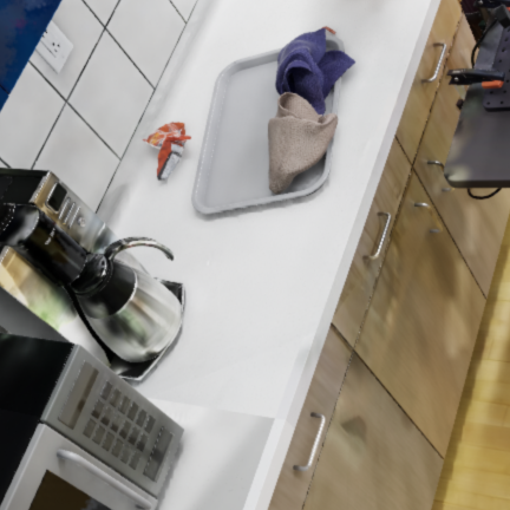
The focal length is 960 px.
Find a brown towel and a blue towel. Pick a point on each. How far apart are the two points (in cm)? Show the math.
Brown towel: at (291, 135), depth ≈ 180.3 cm
Blue towel: at (306, 64), depth ≈ 188.4 cm
Offset in the image plane ≈ 15.5 cm
Depth offset = 188.4 - 180.3 = 8.1 cm
Distance = √(offset in the image plane² + depth offset²) = √(15.5² + 8.1²) = 17.5 cm
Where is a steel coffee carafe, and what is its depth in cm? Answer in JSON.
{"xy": [115, 313], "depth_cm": 166.5}
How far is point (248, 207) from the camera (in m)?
1.864
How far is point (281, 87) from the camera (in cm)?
191.8
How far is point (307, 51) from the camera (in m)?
1.898
